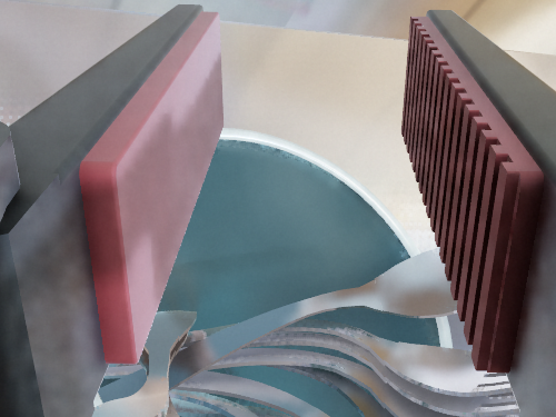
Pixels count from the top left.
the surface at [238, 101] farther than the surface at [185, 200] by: 14.0 centimeters
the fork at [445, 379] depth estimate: 19.5 centimeters
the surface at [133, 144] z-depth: 6.5 centimeters
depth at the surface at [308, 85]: 25.2 centimeters
